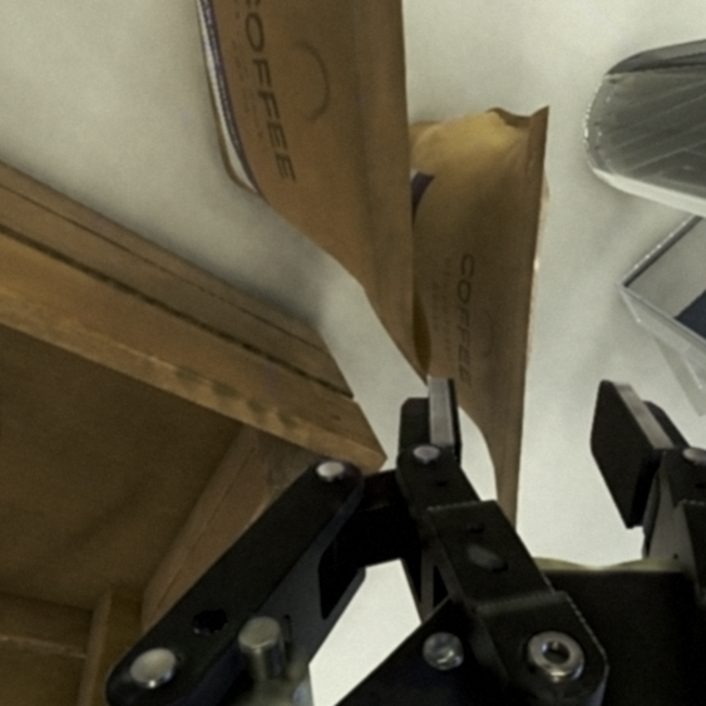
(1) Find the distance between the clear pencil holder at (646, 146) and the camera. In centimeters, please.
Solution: approx. 27.7 cm
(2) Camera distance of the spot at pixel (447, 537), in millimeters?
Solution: approx. 87 mm
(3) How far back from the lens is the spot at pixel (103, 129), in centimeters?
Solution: approx. 29.3 cm
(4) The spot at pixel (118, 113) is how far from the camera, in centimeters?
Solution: approx. 29.2 cm
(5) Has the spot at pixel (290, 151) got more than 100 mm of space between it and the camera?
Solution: yes
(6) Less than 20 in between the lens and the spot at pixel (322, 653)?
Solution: yes
